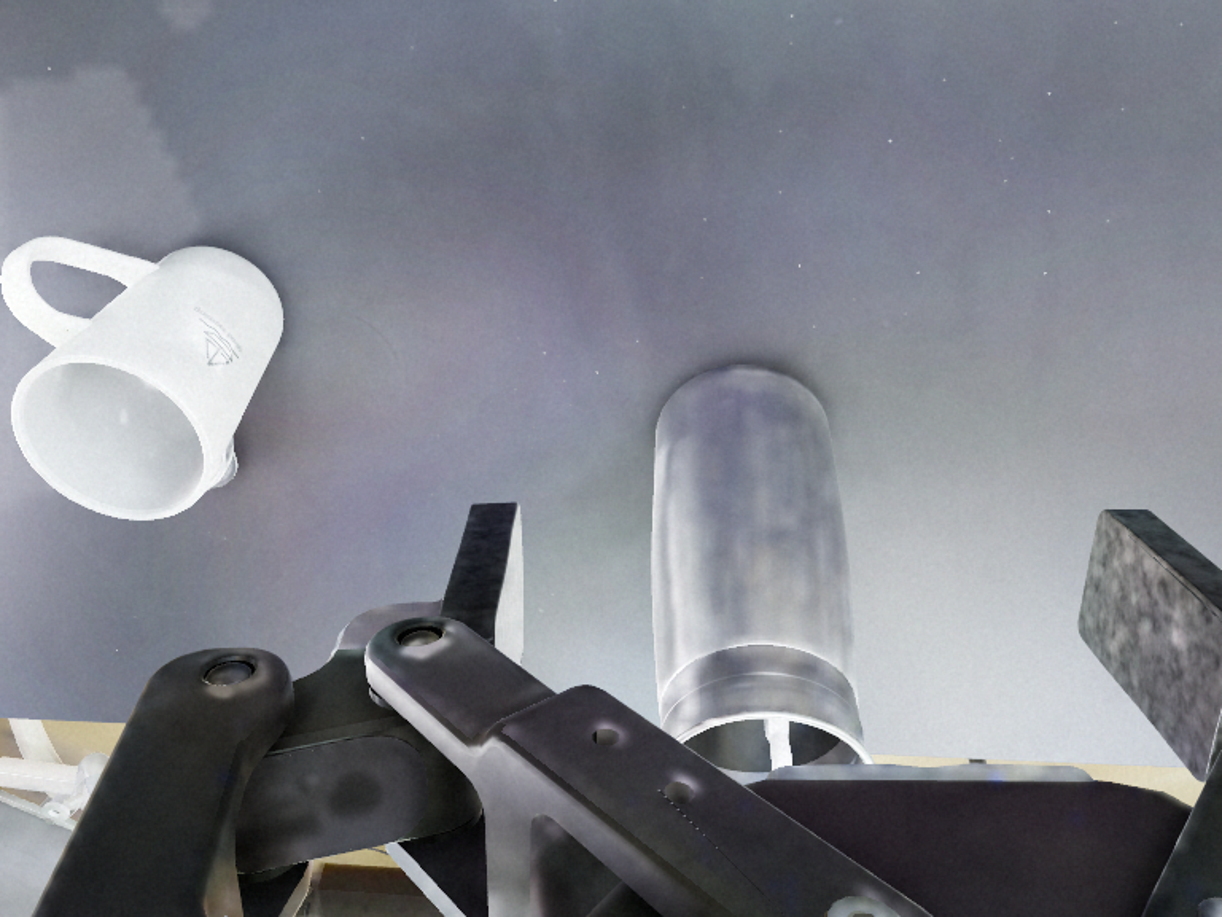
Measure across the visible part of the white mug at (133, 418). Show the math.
Real size: about 12.5 cm
Endpoints: (127, 518), (144, 259)
Size in the image = sqrt((144 - 127)^2 + (518 - 259)^2) = 260 px
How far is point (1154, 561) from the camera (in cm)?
14.0
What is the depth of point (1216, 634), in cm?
12.6
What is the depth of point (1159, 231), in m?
0.50
